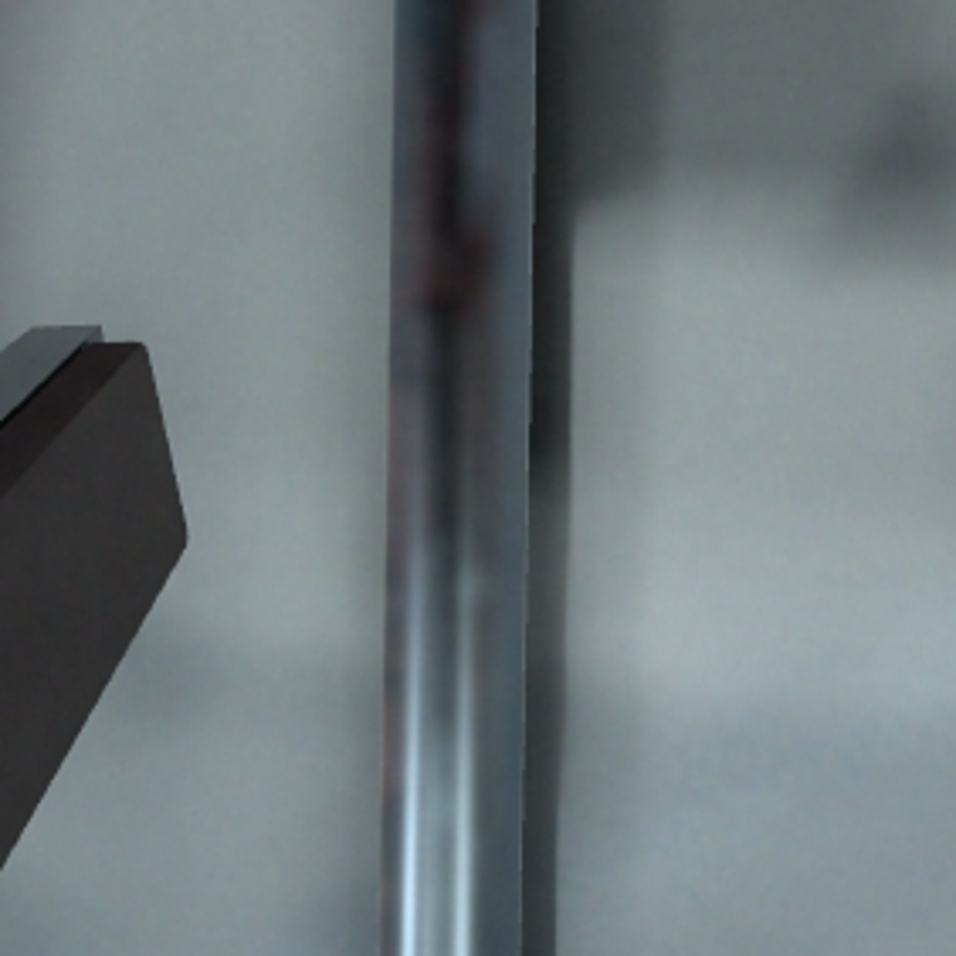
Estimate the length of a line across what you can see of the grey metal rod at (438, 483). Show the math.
Real size ≈ 1.2 cm
Opposite edges: (386, 483), (528, 485)
Size in pixels = √((528 - 386)² + (485 - 483)²) = 142 px
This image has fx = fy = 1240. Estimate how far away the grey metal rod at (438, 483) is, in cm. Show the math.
Depth = focal length · real size / size in pixels = 1240 · 1.2 / 142 = 10.5 cm
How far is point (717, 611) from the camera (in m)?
0.11
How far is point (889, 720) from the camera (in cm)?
10.9
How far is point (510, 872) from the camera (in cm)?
10.7
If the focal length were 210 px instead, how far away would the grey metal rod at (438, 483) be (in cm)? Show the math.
Depth = focal length · real size / size in pixels = 210 · 1.2 / 142 = 1.8 cm
